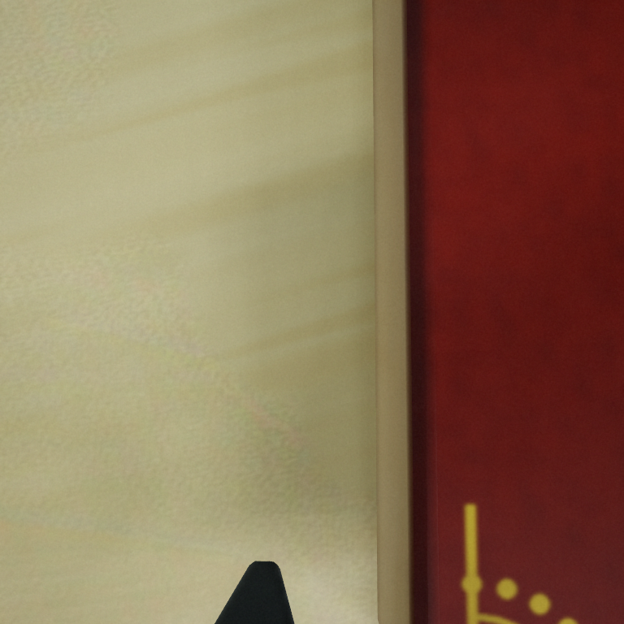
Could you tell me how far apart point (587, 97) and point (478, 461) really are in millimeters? Close to 62 mm.
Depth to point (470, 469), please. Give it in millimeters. I'd estimate 105 mm.
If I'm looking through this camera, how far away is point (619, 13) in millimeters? Point (619, 13) sits about 111 mm away.
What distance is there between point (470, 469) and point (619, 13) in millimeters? I get 79 mm.
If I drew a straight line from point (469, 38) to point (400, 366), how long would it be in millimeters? Roughly 56 mm.
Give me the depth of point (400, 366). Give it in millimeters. 115 mm or so.
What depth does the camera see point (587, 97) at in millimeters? Somewhere near 110 mm.
